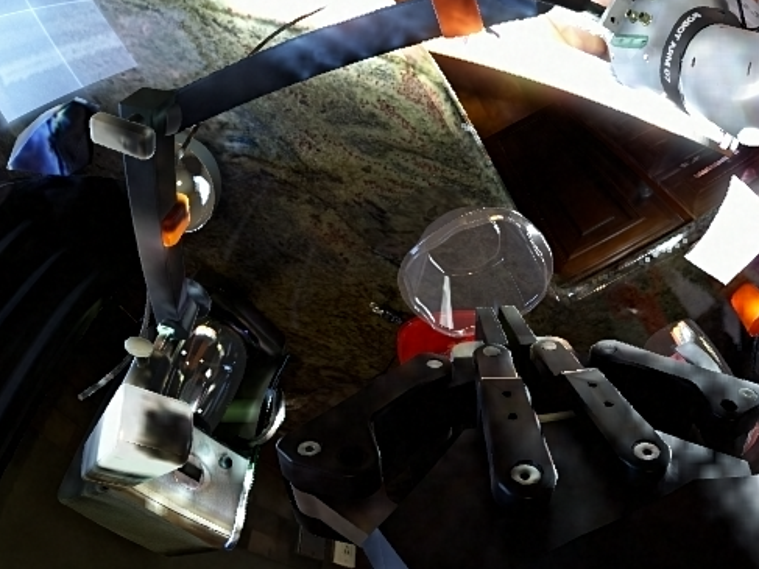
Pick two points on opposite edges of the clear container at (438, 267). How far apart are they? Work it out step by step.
Actual size ≈ 17.7 cm
Edges: (402, 296), (545, 240)
Size in pixels = √((545 - 402)² + (296 - 240)²) = 154 px
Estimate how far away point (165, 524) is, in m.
0.303
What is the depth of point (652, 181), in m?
0.734
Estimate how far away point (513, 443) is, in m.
0.071
